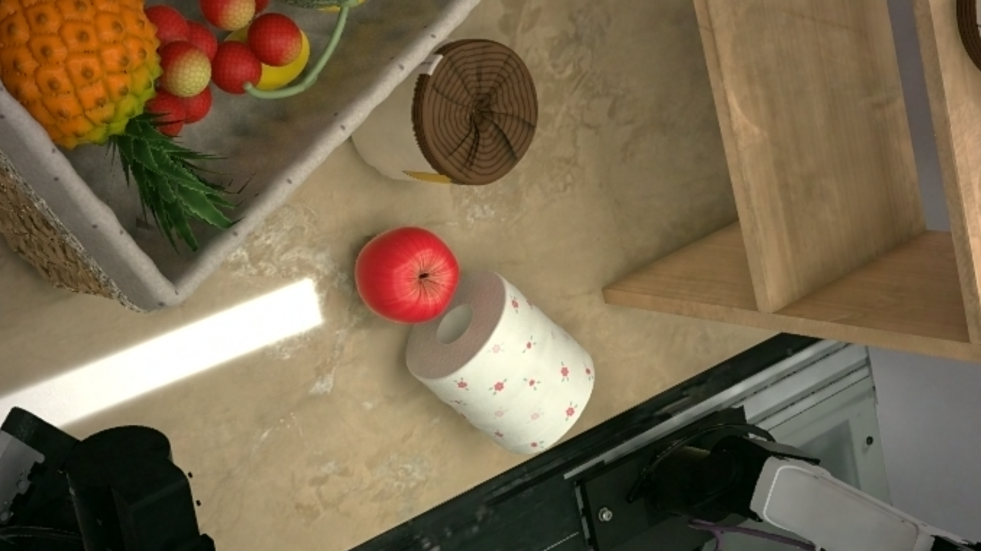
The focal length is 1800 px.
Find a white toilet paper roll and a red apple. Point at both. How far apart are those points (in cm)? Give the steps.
White toilet paper roll: pixel (528, 368), depth ≈ 144.7 cm
Red apple: pixel (407, 282), depth ≈ 141.0 cm
Difference in the image plane ≈ 11.7 cm
Depth difference = 144.7 − 141.0 = 3.7 cm
Straight-line distance = √(difference in the image plane² + depth difference²) = √(11.7² + 3.7²) = 12.3 cm
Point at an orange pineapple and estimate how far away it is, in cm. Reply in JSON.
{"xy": [55, 75], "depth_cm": 109.6}
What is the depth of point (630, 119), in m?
1.62
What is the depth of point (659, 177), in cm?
165.1
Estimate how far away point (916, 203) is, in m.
1.55
